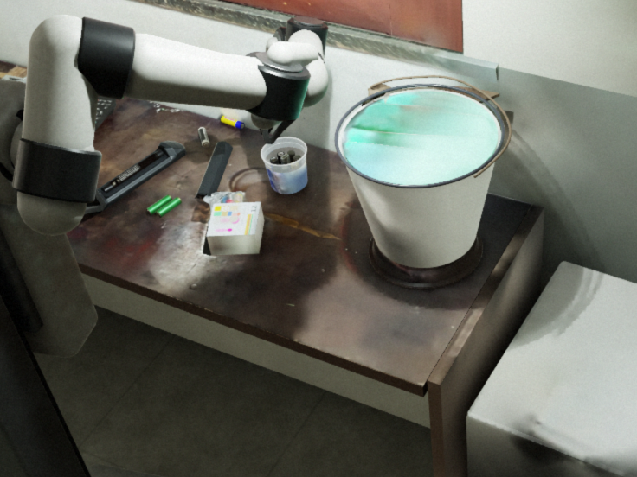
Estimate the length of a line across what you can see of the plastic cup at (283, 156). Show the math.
True span: about 10.2 cm
Endpoints: (283, 136), (283, 193)
Span in pixels = 193 - 136 = 57 px
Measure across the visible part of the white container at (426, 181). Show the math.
True span: about 22.5 cm
Endpoints: (341, 161), (486, 196)
Span in pixels = sqrt((486 - 341)^2 + (196 - 161)^2) = 149 px
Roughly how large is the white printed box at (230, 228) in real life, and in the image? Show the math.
True span: about 9.5 cm
Endpoints: (207, 228), (262, 228)
Span in pixels = 262 - 207 = 55 px
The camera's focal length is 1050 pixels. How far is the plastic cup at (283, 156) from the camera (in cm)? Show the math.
Distance = focal length * true span / span in pixels = 1050 * 10.2 / 57 = 187.9 cm
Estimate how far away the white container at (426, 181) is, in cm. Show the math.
Distance = focal length * true span / span in pixels = 1050 * 22.5 / 149 = 158.6 cm
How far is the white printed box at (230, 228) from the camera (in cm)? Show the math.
Distance = focal length * true span / span in pixels = 1050 * 9.5 / 55 = 181.4 cm
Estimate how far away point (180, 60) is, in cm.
125.9
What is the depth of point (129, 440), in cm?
245.9
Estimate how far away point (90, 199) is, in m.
1.257
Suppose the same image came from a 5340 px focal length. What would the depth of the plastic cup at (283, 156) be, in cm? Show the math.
Distance = focal length * true span / span in pixels = 5340 * 10.2 / 57 = 955.6 cm
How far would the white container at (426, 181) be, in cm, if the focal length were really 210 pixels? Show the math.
Distance = focal length * true span / span in pixels = 210 * 22.5 / 149 = 31.7 cm
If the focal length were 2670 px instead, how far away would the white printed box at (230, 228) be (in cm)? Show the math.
Distance = focal length * true span / span in pixels = 2670 * 9.5 / 55 = 461.2 cm
